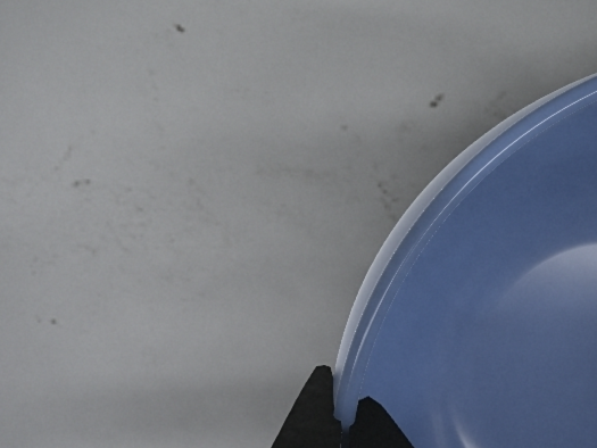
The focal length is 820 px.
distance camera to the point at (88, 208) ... 21 cm
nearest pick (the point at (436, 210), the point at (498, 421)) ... the point at (436, 210)
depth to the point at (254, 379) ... 22 cm
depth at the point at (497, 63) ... 22 cm
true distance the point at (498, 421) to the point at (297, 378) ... 6 cm
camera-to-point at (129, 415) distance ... 21 cm
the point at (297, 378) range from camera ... 22 cm
